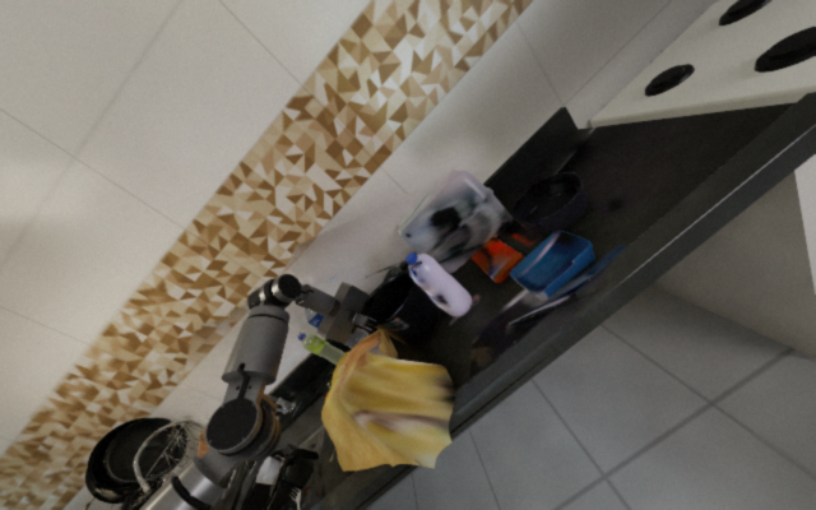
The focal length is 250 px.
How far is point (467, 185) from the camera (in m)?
0.804
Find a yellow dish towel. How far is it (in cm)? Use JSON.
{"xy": [402, 421], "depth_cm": 56.1}
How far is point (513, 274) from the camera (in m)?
0.635
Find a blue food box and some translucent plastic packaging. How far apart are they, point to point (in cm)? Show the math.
Blue food box: pixel (551, 270), depth ~ 55.9 cm
Translucent plastic packaging: pixel (480, 212), depth ~ 83.1 cm
Difference in the image plane ~ 19.4 cm
Depth difference = 83.1 - 55.9 = 27.2 cm
Distance = sqrt(difference in the image plane**2 + depth difference**2) = sqrt(19.4**2 + 27.2**2) = 33.4 cm
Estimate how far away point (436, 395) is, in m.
0.575
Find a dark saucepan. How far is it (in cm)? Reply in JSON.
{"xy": [568, 191], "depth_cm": 74.7}
